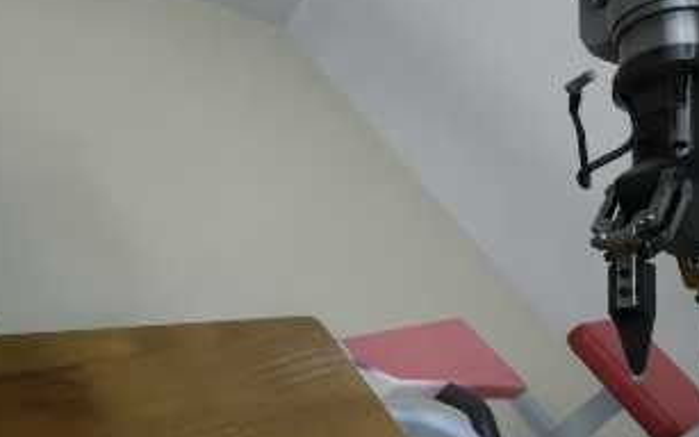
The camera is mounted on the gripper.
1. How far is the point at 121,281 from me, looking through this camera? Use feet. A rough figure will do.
Approximately 5 feet.
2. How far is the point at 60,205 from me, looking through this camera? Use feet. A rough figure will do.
Approximately 6 feet.
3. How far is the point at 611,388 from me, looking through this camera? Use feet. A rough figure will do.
Approximately 6 feet.
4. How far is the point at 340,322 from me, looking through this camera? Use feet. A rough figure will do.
Approximately 7 feet.
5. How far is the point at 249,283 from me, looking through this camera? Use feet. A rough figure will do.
Approximately 6 feet.
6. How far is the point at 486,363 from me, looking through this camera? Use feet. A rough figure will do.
Approximately 5 feet.
